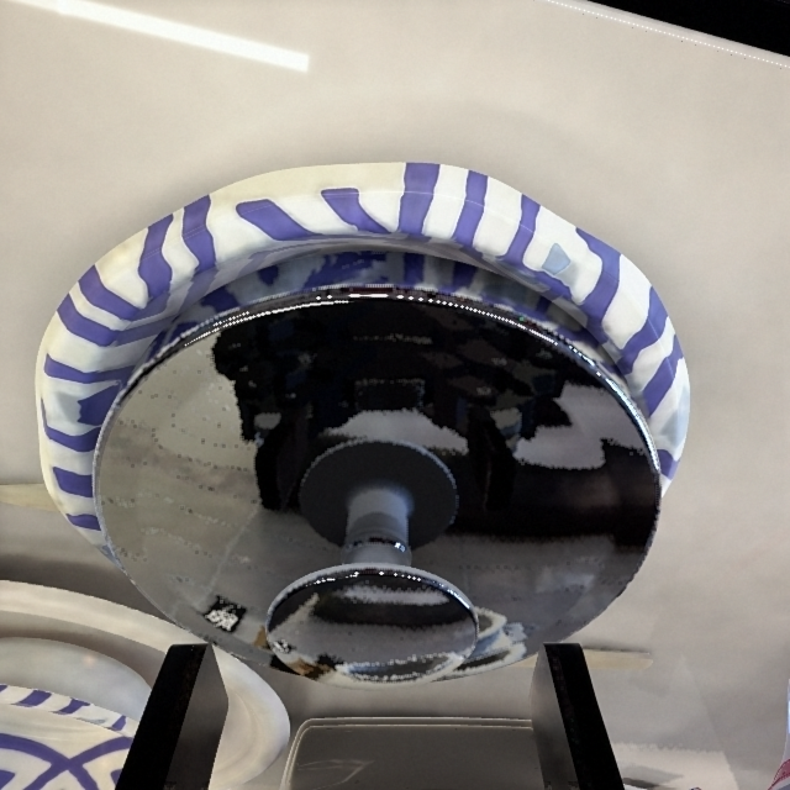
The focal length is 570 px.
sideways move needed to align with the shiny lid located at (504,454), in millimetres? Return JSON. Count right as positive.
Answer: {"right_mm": 25}
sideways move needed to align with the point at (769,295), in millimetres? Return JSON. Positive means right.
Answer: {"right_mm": 102}
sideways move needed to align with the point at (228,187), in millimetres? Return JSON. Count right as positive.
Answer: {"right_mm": -24}
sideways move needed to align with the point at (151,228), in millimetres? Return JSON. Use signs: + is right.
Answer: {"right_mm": -39}
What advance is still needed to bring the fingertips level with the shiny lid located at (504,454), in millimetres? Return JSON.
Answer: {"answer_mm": 20}
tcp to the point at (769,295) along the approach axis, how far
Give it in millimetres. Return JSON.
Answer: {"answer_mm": 71}
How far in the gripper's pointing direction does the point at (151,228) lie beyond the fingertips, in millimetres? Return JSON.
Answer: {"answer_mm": 32}
